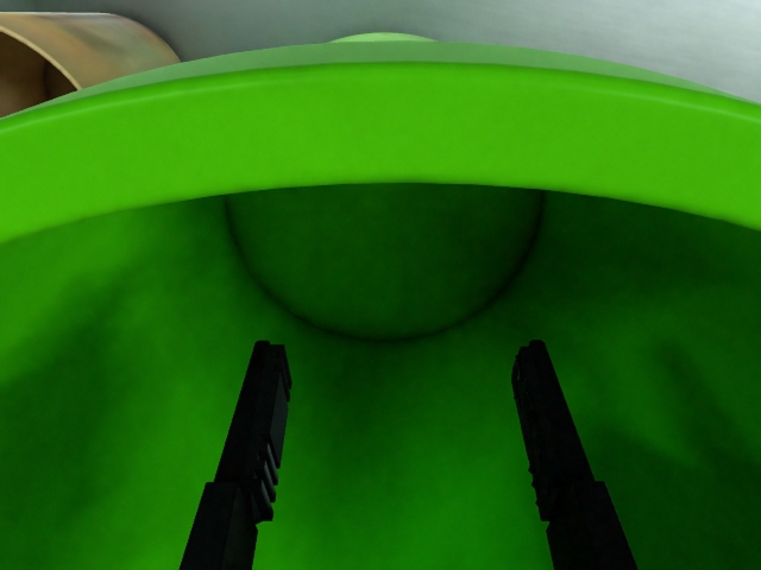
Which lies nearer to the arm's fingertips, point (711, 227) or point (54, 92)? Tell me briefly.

Looks like point (711, 227).

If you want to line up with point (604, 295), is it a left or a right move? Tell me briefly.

Right, I think.

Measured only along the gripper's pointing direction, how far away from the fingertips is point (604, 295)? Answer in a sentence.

That'd be 12.5 cm.

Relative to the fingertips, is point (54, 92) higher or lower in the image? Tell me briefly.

In the image, point (54, 92) appears higher than the fingertips.

